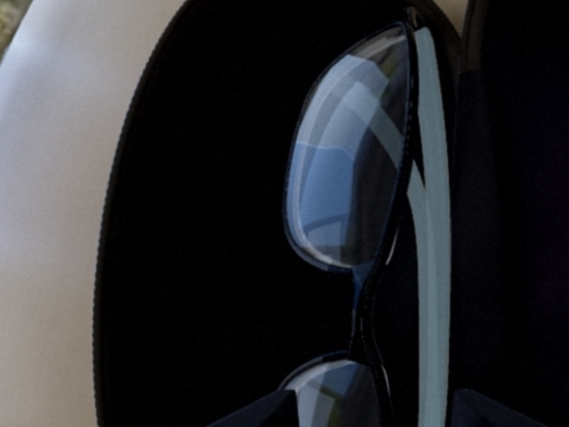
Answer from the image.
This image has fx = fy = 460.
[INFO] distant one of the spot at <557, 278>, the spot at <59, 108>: the spot at <59, 108>
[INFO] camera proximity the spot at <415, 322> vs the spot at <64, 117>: the spot at <415, 322>
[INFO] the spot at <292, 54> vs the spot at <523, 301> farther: the spot at <292, 54>
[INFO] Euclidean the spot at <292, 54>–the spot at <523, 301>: 84 mm
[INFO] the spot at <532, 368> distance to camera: 77 mm
